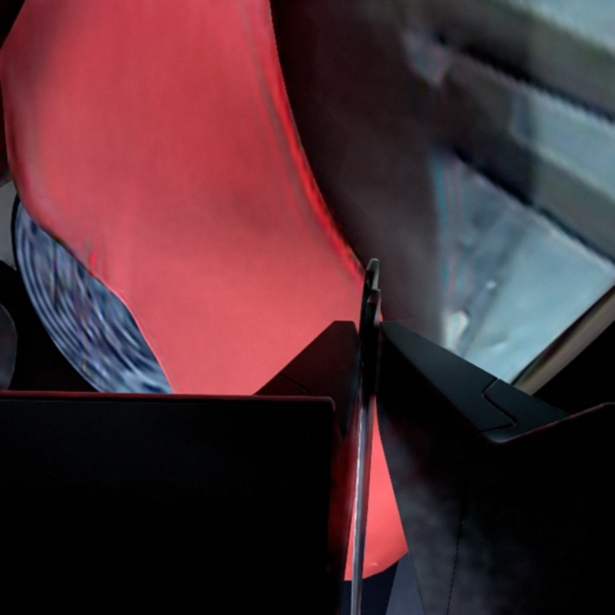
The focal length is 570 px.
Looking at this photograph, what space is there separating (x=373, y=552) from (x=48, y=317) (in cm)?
17.0

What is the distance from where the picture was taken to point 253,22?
11.7cm

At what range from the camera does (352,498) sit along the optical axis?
13.1cm

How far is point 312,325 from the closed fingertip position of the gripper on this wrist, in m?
0.047

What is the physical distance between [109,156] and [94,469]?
123 mm

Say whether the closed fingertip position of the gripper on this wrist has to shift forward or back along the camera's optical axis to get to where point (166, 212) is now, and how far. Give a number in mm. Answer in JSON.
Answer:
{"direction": "forward", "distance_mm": 36}

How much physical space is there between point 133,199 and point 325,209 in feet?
0.172

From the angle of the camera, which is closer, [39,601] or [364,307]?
[39,601]

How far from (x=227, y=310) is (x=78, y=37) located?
78 mm

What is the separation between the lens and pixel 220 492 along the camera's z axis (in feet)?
0.131

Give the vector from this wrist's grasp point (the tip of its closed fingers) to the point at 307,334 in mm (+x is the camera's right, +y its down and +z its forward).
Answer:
(-10, 0, 50)

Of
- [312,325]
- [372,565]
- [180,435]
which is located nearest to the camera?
[180,435]

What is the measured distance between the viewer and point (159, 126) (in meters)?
0.141

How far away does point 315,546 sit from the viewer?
0.042 meters

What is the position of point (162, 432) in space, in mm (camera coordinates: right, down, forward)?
(-10, 8, 38)

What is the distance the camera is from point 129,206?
15.0 cm

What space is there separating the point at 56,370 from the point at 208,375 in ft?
0.333

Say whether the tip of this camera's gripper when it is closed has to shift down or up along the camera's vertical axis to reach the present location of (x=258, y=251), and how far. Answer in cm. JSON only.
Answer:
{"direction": "up", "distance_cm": 2.2}

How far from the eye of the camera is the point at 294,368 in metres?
0.080

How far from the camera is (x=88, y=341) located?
0.200 m

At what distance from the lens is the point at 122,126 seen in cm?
14.3

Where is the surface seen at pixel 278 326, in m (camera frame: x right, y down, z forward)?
(-0.008, 0.005, 0.164)

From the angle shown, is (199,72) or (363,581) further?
(363,581)

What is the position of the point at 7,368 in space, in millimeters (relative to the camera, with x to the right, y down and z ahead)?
(-110, 22, 211)

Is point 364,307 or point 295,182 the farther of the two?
point 295,182

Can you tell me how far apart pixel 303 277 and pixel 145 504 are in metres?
0.110

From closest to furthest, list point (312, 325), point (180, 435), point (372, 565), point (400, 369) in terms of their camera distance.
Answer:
point (180, 435)
point (400, 369)
point (312, 325)
point (372, 565)
